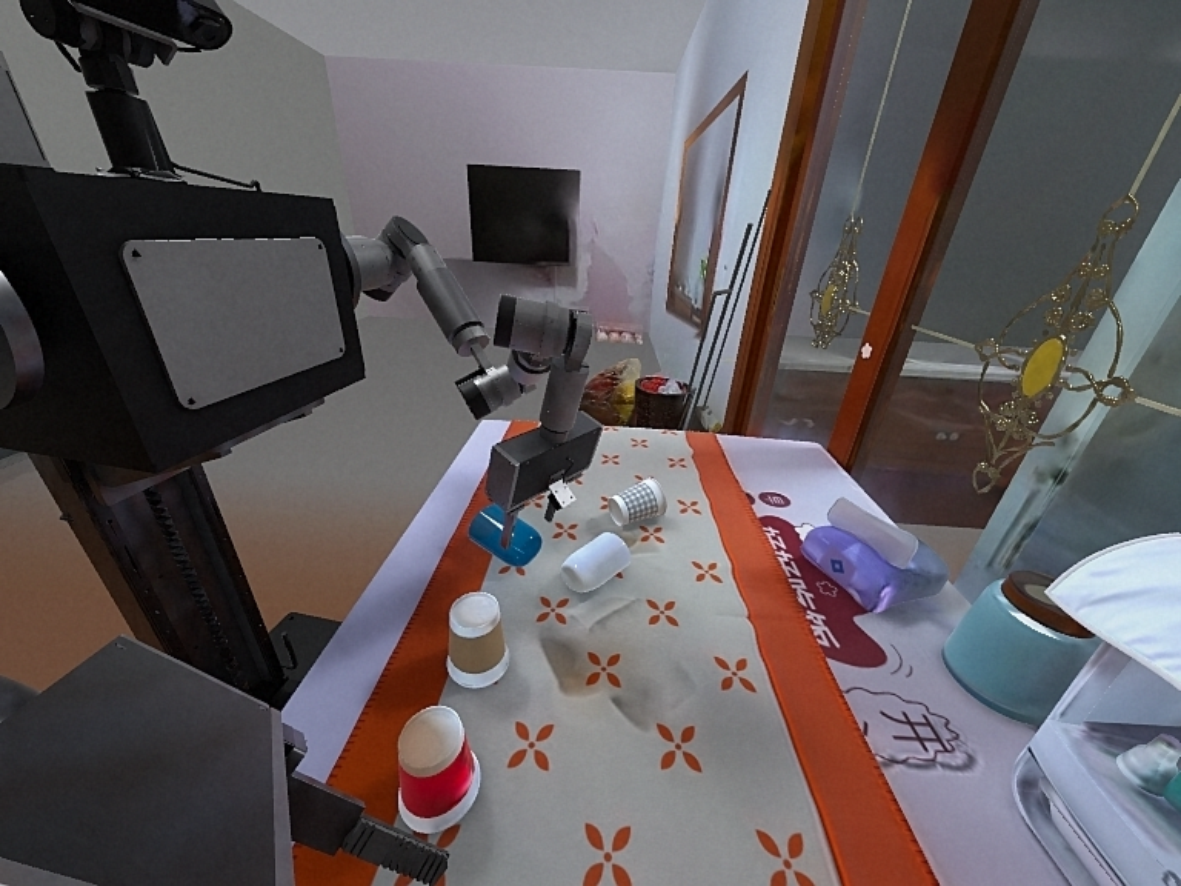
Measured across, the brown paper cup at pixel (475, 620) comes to 6 centimeters.
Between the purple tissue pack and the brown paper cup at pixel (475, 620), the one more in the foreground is the brown paper cup.
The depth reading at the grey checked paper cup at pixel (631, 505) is 76 centimeters.
